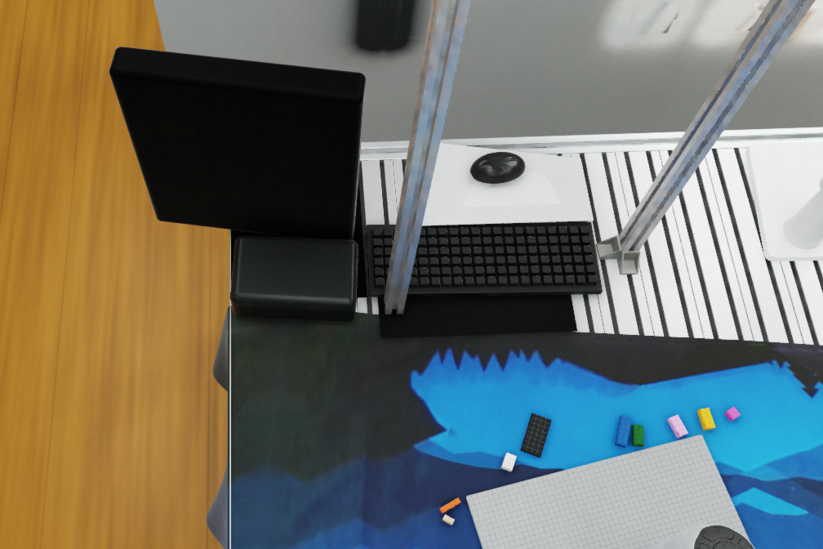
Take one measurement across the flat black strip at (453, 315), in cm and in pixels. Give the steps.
Actual span ≈ 32.1 cm
Edge pixels: (378, 318), (573, 312)
Span in the image = sqrt((573 - 378)^2 + (318 - 312)^2) = 195 px
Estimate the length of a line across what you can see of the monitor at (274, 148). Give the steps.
Actual span ≈ 33.8 cm
Edge pixels: (129, 133), (359, 158)
Span in the image = sqrt((359 - 129)^2 + (158 - 133)^2) = 231 px
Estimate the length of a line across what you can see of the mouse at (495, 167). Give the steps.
Actual span ≈ 9.4 cm
Edge pixels: (470, 167), (524, 167)
Span in the image = 524 - 470 = 54 px
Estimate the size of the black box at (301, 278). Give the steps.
Actual span ≈ 19.7 cm
Edge pixels: (232, 276), (356, 281)
Span in the image = sqrt((356 - 232)^2 + (281 - 276)^2) = 124 px
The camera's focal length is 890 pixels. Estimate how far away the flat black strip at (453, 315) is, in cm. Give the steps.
Depth = focal length * actual span / span in the image = 890 * 32.1 / 195 = 146.5 cm
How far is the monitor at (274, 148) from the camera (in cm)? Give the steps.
Depth = focal length * actual span / span in the image = 890 * 33.8 / 231 = 130.2 cm
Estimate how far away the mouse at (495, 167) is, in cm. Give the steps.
Depth = focal length * actual span / span in the image = 890 * 9.4 / 54 = 154.9 cm
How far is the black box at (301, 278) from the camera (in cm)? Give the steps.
Depth = focal length * actual span / span in the image = 890 * 19.7 / 124 = 141.4 cm
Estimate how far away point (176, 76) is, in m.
1.168
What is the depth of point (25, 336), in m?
2.255
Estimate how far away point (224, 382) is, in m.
1.654
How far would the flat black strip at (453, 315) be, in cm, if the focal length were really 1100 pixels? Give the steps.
Depth = focal length * actual span / span in the image = 1100 * 32.1 / 195 = 181.1 cm
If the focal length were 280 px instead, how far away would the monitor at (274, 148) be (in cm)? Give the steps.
Depth = focal length * actual span / span in the image = 280 * 33.8 / 231 = 41.0 cm
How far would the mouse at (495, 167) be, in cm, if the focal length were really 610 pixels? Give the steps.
Depth = focal length * actual span / span in the image = 610 * 9.4 / 54 = 106.2 cm
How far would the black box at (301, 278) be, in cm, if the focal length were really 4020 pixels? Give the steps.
Depth = focal length * actual span / span in the image = 4020 * 19.7 / 124 = 638.7 cm
